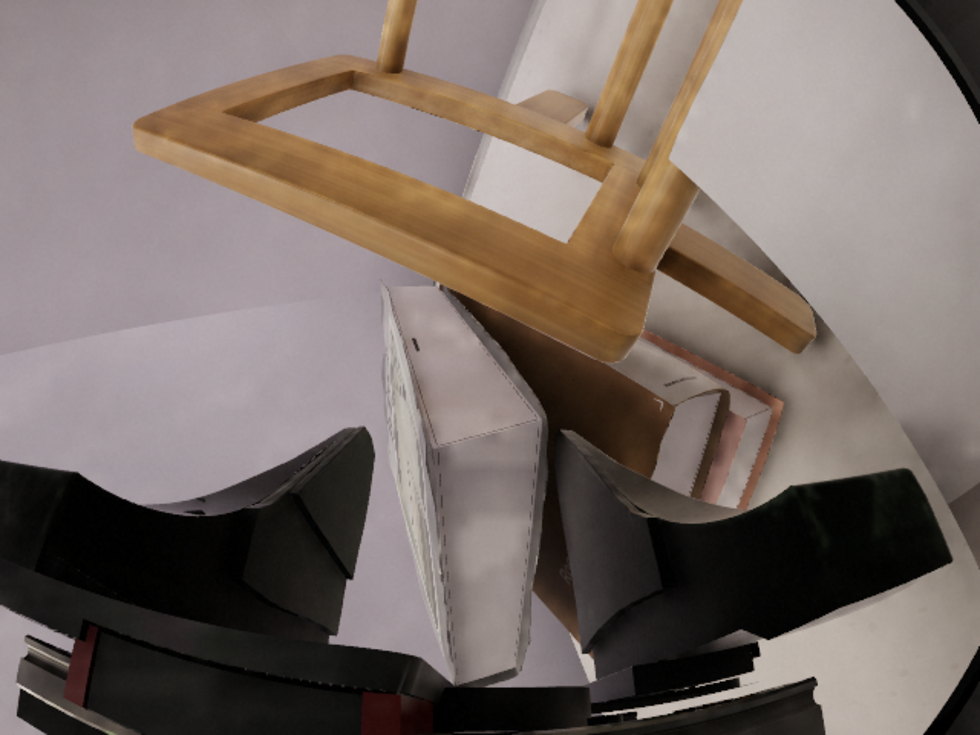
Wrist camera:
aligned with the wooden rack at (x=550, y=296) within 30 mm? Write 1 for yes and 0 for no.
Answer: 0
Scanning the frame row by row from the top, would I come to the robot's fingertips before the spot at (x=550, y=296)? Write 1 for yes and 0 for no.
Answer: 0
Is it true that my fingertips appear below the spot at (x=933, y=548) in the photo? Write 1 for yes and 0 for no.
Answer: 0
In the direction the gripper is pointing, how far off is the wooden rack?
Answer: 6 mm
